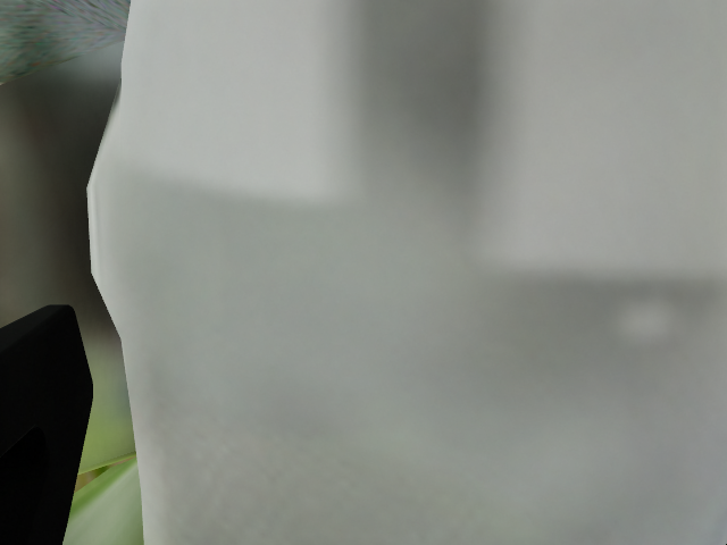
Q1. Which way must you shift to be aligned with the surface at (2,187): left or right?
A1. With respect to the fingers, the surface at (2,187) is located on the left.

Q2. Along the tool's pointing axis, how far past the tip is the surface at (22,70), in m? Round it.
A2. For the fingertips to be even with the surface at (22,70), the arm must advance 0.05 m.

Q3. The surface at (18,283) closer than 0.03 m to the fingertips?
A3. no

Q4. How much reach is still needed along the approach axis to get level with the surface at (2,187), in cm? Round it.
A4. The remaining forward travel before the fingers are even with the surface at (2,187) is 4 cm.

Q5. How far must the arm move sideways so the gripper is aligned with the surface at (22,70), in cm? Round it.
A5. Laterally, the surface at (22,70) lies away from the gripper tips by 6 cm left.

